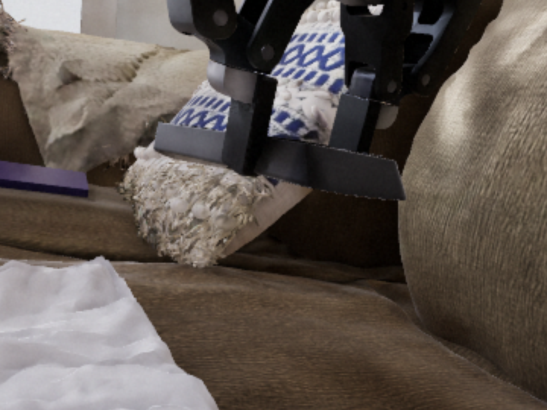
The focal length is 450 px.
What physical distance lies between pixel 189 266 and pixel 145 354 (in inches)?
8.81

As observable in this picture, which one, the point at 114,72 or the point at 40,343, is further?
the point at 114,72

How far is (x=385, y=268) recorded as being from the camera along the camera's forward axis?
0.593m

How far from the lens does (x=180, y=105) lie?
0.930 meters

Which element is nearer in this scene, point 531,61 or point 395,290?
point 531,61

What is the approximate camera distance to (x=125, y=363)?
18.2cm

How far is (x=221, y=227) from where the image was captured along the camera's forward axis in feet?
1.331

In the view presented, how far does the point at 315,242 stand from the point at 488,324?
1.046 feet

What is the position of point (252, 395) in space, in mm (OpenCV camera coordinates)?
(-9, 89, 209)

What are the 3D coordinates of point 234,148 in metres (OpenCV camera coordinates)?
(-0.014, -0.021, 0.173)

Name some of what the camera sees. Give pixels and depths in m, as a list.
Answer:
- cream blanket (108, 117): 0.903 m

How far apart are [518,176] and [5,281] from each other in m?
0.315

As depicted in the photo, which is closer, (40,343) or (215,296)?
(40,343)

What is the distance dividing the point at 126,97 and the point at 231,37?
834 mm

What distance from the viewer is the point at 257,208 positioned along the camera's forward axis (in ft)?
1.404

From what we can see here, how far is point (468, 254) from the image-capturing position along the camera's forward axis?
31.3cm

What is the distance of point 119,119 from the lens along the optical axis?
90.6cm

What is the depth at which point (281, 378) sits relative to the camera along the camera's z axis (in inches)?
9.06
